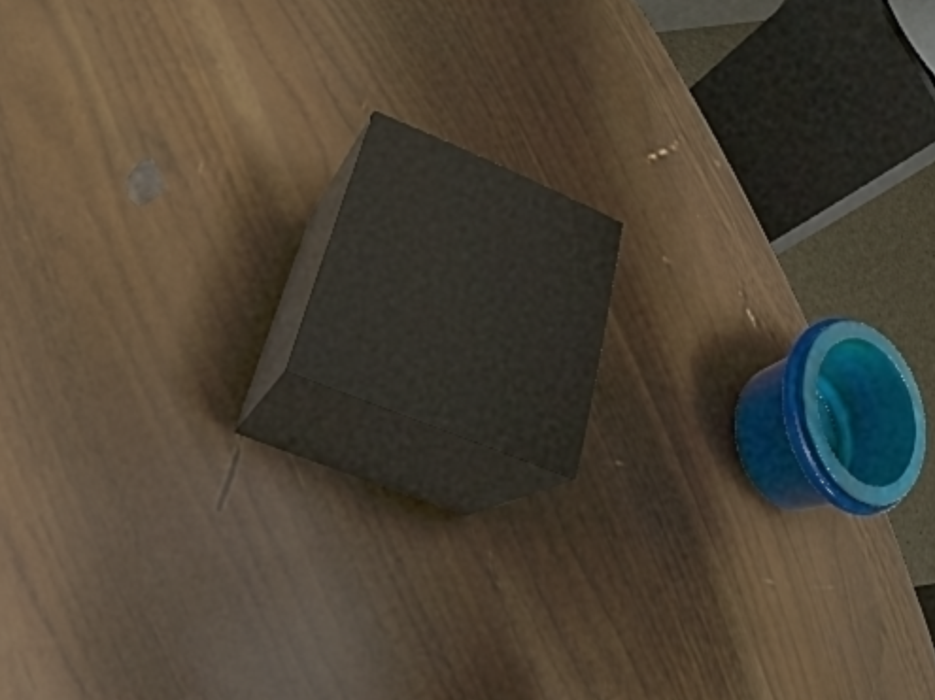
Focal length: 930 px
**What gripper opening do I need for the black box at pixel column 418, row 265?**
10.1 centimetres

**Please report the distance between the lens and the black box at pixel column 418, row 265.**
25.8 centimetres

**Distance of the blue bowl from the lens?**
33.3 centimetres

